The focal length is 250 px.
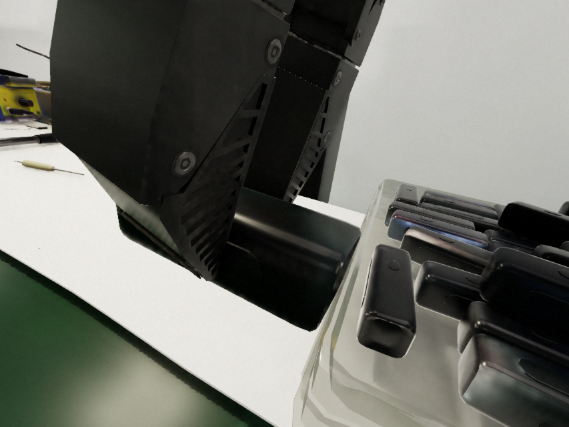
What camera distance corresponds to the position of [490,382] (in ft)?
0.39

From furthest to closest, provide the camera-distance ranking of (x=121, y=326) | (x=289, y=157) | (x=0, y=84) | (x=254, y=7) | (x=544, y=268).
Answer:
1. (x=0, y=84)
2. (x=121, y=326)
3. (x=544, y=268)
4. (x=289, y=157)
5. (x=254, y=7)

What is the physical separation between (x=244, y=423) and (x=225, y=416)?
0.45 inches

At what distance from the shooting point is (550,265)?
0.475 feet

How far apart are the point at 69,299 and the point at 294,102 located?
0.24 metres

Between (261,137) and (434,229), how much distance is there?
0.24 m

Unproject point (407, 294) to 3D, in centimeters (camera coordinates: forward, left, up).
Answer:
(16.5, -8.1, -5.4)

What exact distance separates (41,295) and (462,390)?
0.30 m

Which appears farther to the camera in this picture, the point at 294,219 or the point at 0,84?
the point at 0,84

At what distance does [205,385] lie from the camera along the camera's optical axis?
16.1cm

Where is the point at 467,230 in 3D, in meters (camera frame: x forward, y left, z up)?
(0.267, -0.199, -0.018)

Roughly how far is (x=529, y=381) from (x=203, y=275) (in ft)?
0.51

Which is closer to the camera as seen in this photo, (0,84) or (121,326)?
(121,326)

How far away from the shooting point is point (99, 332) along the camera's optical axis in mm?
188

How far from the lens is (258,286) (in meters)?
0.08

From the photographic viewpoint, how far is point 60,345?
17.7 cm

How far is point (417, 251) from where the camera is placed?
0.25 metres

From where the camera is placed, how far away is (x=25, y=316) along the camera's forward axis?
0.20 metres

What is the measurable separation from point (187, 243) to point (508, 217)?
34.0 centimetres

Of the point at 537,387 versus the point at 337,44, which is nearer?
the point at 337,44

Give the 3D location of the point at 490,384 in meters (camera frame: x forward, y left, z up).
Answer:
(0.119, -0.100, -0.083)

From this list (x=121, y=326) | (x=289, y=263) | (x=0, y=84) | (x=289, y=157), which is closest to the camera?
(x=289, y=263)

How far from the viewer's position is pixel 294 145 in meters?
0.09
